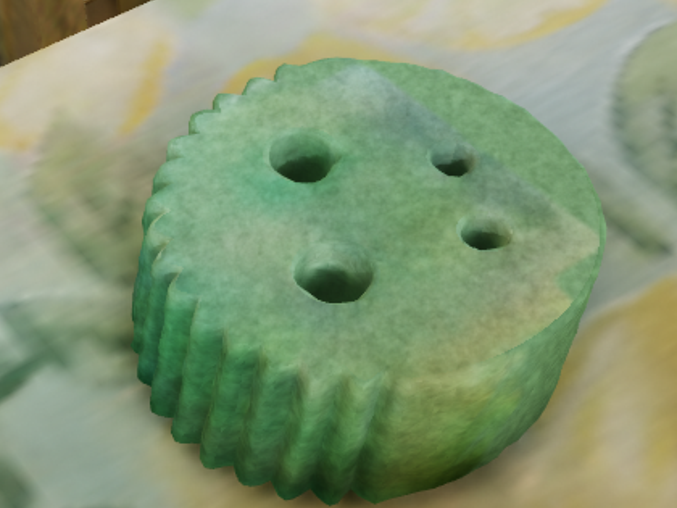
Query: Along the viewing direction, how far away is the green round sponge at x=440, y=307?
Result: Roughly 35.3 cm.
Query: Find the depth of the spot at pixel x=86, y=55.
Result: It's about 45.3 cm away.
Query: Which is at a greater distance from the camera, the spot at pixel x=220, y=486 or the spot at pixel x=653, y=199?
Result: The spot at pixel x=653, y=199 is deeper.
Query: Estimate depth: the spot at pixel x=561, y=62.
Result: 46.1 cm from the camera.
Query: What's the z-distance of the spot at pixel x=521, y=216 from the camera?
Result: About 37.2 cm.
